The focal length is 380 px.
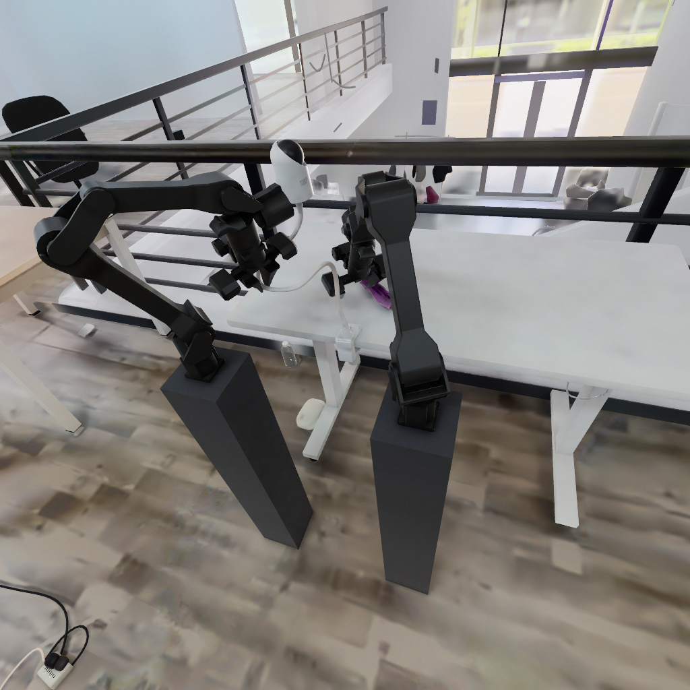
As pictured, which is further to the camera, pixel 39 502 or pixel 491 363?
pixel 39 502

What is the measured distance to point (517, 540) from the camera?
1.31 m

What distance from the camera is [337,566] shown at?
4.293 feet

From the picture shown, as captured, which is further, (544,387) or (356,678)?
(544,387)

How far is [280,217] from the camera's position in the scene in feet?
2.31

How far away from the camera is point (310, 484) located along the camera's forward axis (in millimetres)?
1536

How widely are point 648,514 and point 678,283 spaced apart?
0.84 meters

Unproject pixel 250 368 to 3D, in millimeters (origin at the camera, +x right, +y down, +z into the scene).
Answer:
(-215, 54, 862)

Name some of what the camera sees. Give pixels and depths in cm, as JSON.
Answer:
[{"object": "white power strip", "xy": [60, 668], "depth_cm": 115.8}, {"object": "dark metal railing", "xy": [533, 154], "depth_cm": 119.0}]

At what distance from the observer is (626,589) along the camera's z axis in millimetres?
1184

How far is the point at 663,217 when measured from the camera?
1212mm

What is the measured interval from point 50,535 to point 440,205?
1.99m

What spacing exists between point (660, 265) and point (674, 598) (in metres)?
1.00

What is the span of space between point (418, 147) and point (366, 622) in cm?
154.5

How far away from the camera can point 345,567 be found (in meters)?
1.30

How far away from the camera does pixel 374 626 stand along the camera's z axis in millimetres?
1177

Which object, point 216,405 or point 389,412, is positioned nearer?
point 389,412

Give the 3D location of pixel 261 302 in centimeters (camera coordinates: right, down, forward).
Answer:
(-25.0, -12.7, 114.3)
